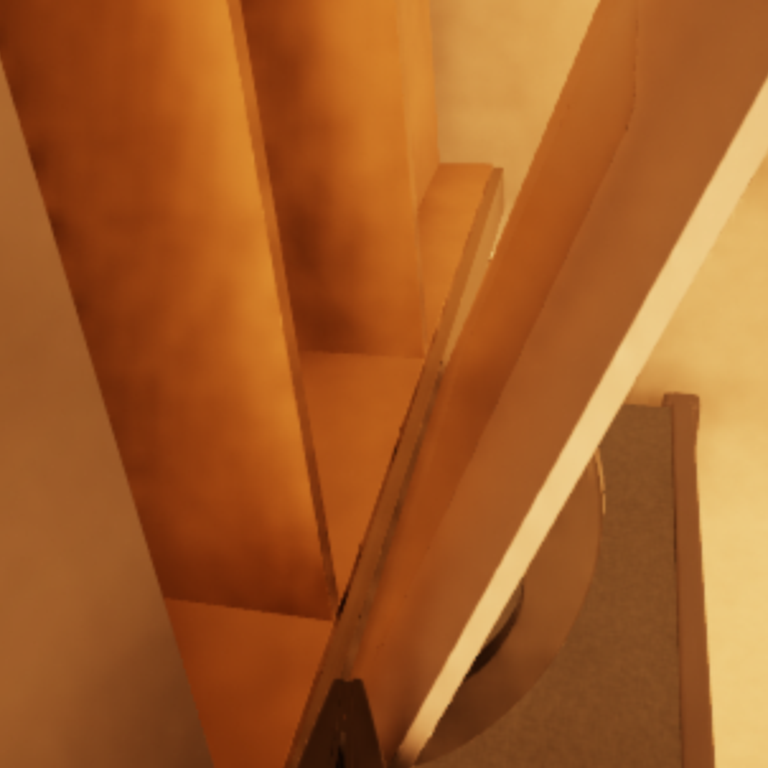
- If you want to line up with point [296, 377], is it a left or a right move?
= left
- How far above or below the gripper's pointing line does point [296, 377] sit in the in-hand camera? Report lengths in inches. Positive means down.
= -1.3
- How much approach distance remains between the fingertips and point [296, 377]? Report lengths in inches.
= 5.0
